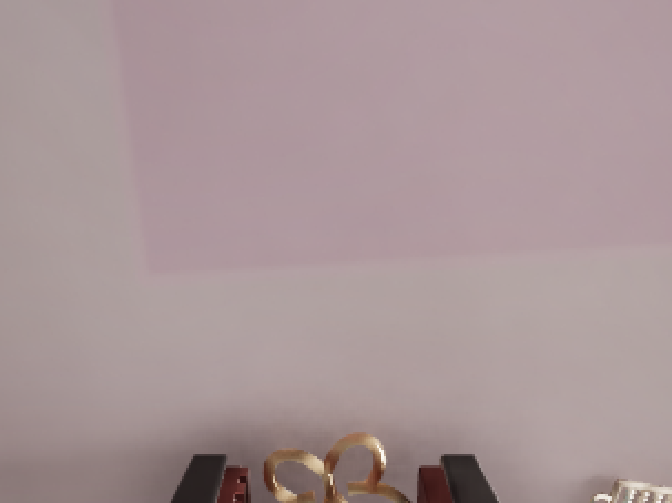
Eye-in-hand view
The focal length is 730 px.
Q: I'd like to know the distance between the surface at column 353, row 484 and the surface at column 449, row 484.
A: Roughly 1.3 centimetres.
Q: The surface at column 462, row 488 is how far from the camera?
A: Roughly 8.7 centimetres.
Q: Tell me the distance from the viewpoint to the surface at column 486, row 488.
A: Roughly 8.7 centimetres.
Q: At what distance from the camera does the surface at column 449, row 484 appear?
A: Roughly 8.9 centimetres.
